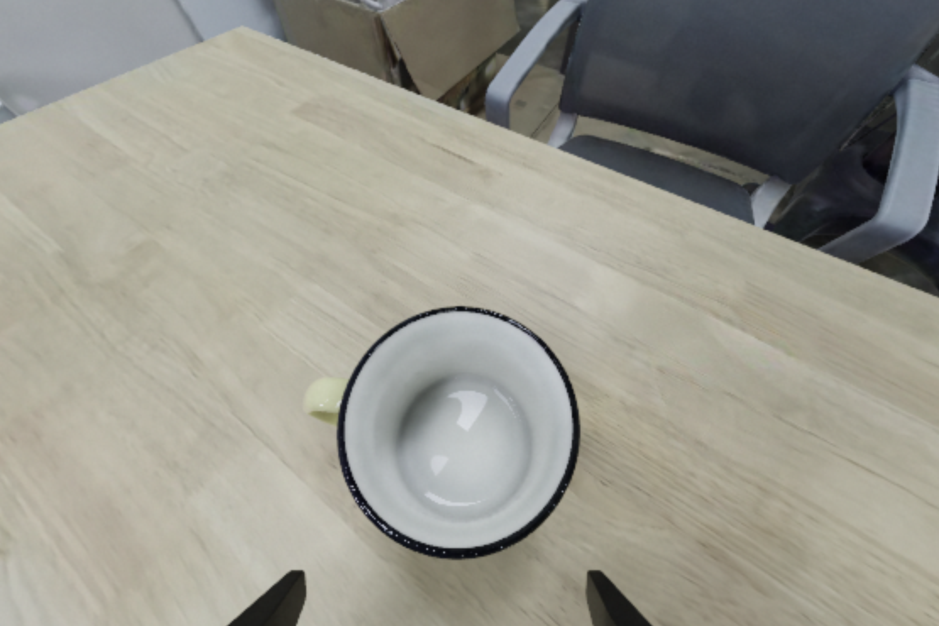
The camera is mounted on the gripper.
<question>To center the gripper's aim on point [472, 405], which vertical direction in the camera picture?
A. up
B. down</question>
<answer>A.</answer>
<question>Are the gripper and point [378, 263] aligned to within 50 mm?
A. No
B. Yes</question>
<answer>A.</answer>
<question>Estimate how far point [472, 405] sits to the left or right of the gripper tips.</question>
<answer>Right 9 mm.</answer>
<question>Which is nearer the gripper: point [931, 461], or the yellow mug at [454, 422]?
A. the yellow mug at [454, 422]
B. point [931, 461]</question>
<answer>A.</answer>
